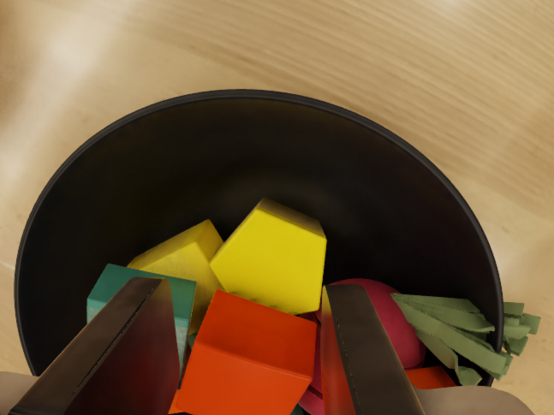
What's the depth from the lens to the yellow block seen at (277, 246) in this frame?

13.2 centimeters.

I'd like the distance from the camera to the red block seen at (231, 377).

11.1 centimeters.

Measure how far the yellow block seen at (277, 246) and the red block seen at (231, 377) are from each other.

4.5 centimeters.

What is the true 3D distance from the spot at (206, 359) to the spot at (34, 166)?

14.1 centimeters.

